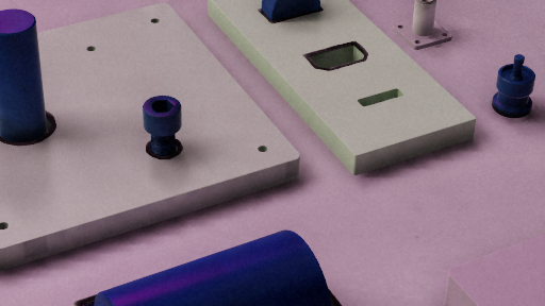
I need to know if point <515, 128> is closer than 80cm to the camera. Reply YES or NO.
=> YES
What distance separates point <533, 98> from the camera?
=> Approximately 48.0cm.
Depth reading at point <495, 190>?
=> Maybe 43.6cm.
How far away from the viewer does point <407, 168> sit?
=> It's roughly 44.5cm from the lens.
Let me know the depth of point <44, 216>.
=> I'd say 40.7cm.
